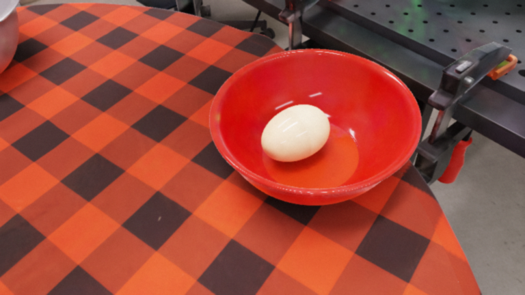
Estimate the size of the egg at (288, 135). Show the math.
Physical span ≈ 5.9 cm
Opposite edges: (262, 147), (328, 119)
Span in pixels = √((328 − 262)² + (147 − 119)²) = 72 px
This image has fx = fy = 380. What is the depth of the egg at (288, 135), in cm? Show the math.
Depth = focal length × physical span / span in pixels = 380 × 5.9 / 72 = 31.1 cm
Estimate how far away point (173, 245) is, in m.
0.289
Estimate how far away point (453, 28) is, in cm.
40.7
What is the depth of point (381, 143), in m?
0.326
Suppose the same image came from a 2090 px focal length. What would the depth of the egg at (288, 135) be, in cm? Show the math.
Depth = focal length × physical span / span in pixels = 2090 × 5.9 / 72 = 171.3 cm
